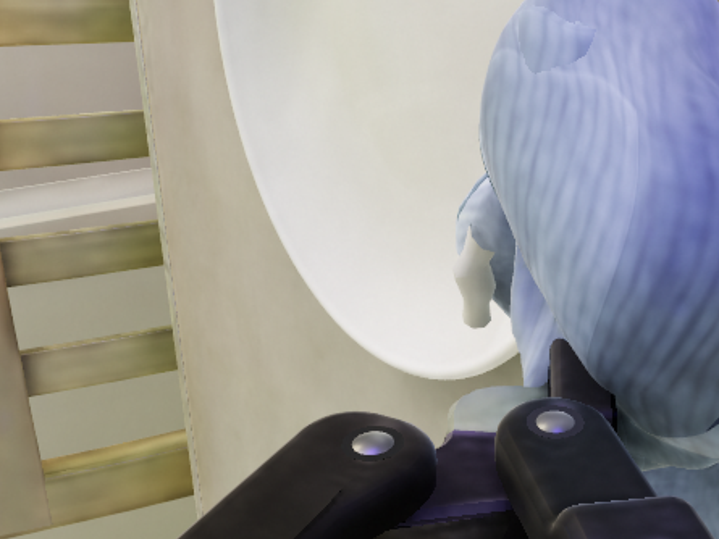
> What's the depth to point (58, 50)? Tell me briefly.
Close to 2011 mm.
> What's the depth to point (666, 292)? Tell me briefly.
Close to 125 mm.
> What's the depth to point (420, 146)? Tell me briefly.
Close to 335 mm.
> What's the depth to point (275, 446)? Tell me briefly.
Close to 504 mm.
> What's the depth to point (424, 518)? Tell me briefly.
Close to 119 mm.
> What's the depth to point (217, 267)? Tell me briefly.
Close to 521 mm.
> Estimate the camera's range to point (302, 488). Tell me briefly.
Roughly 114 mm from the viewpoint.
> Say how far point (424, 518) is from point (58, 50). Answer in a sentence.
My estimate is 1986 mm.
